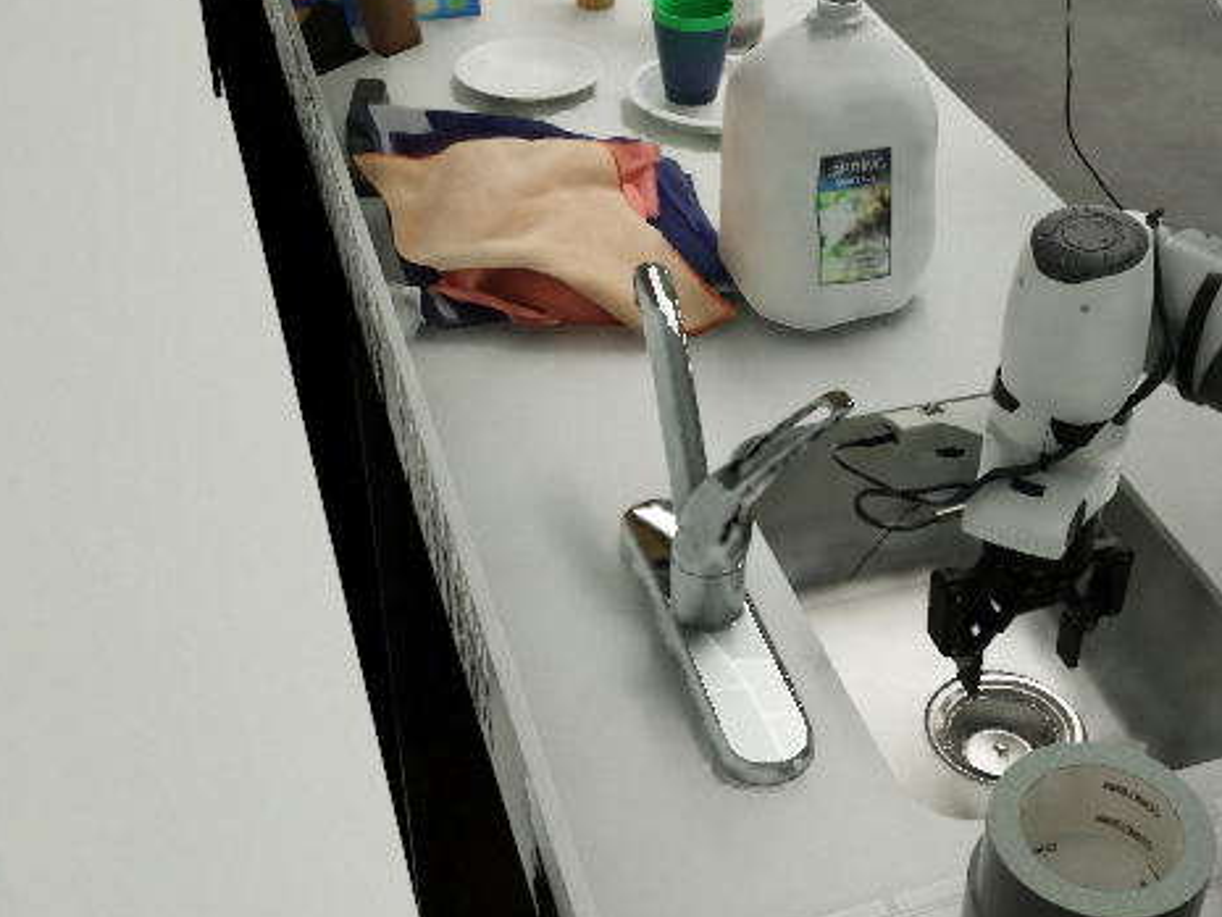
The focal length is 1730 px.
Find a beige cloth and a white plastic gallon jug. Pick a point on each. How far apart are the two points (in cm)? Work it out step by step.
Beige cloth: at (450, 216), depth: about 134.7 cm
White plastic gallon jug: at (844, 135), depth: about 126.3 cm
Difference across the image: about 31.0 cm
Depth difference = 134.7 - 126.3 = 8.4 cm
Total distance = sqrt(difference across the image^2 + depth difference^2) = sqrt(31.0^2 + 8.4^2) = 32.1 cm
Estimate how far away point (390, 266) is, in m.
1.41
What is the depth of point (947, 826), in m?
0.95
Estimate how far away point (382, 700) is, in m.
2.02
